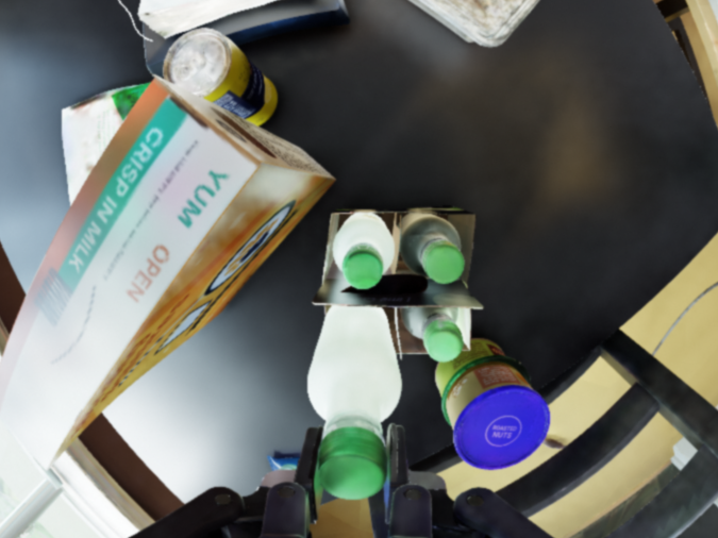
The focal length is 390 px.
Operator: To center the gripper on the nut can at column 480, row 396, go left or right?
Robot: right
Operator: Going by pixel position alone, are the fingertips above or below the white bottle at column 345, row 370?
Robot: below
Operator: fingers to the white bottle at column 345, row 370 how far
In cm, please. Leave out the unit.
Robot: 3.8
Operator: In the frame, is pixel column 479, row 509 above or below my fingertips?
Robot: below
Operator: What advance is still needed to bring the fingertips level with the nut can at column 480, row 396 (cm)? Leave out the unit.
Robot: 14.7
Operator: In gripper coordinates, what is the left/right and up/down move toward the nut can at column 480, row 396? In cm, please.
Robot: right by 9.9, then down by 6.8
